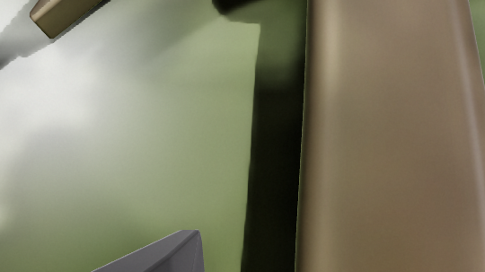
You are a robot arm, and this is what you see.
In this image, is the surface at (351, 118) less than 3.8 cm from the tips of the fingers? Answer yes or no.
yes

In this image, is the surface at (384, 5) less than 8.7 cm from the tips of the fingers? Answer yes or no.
yes

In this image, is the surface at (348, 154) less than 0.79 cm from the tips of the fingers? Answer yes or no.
no

